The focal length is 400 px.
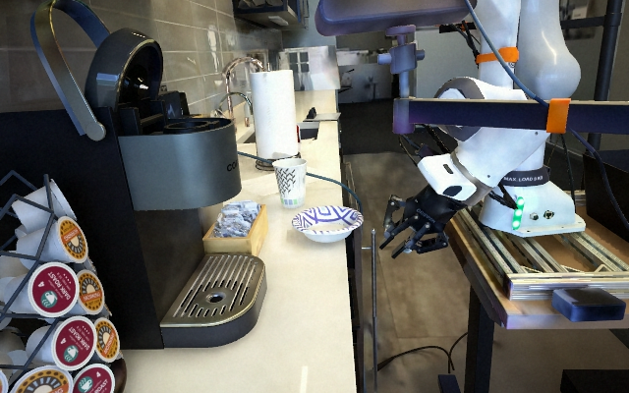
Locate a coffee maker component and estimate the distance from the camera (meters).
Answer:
(226, 280), 0.636 meters

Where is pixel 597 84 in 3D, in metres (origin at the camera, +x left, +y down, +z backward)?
(-0.780, -0.310, -1.116)

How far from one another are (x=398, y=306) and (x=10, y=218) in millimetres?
1833

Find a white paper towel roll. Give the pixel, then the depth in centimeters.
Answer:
(279, 129), 134.0 centimeters

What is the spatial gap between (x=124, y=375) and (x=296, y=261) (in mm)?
353

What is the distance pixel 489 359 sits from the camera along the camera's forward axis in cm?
105.6

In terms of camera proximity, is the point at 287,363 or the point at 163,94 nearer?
the point at 287,363

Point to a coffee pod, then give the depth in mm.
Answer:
(70,339), 398 mm

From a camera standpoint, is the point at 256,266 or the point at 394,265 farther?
the point at 394,265

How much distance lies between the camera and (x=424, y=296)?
212.7 centimetres

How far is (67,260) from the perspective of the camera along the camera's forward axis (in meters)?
0.402

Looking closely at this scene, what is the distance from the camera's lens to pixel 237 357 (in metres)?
0.532

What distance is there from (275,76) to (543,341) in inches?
62.14

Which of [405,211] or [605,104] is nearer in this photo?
[605,104]

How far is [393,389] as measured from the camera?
155.7cm

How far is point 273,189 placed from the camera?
3.898ft

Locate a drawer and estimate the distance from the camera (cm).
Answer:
[350,273], 93.5 cm

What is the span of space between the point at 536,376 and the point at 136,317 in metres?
1.605

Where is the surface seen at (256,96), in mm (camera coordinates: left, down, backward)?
(191, -326, -1321)

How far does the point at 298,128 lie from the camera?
1.622 meters

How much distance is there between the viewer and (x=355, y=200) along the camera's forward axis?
1206mm
